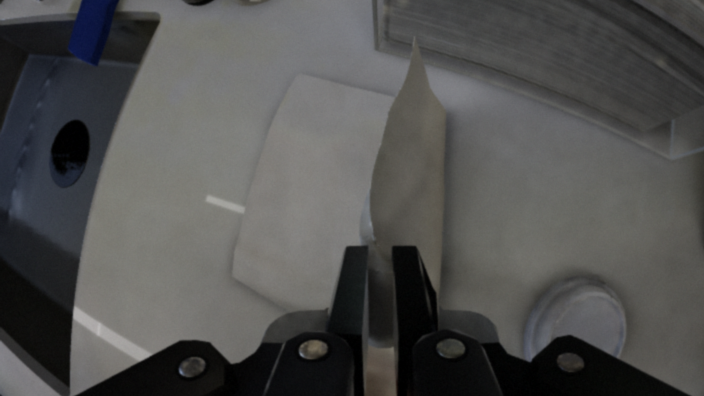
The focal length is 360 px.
- Would moving the gripper 0.1 metres in its pointing direction leave it still before the blue sponge at (87,18)?
A: No
B: Yes
- B
- What is the lateral distance, with direction, from the gripper tips to the blue sponge at (87,18)?
A: 0.32 metres left
B: 0.32 metres right
- A
- Which way, up or down in the wrist camera picture, should the jaws move so they point straight at the blue sponge at (87,18)?
A: up
B: down
- A
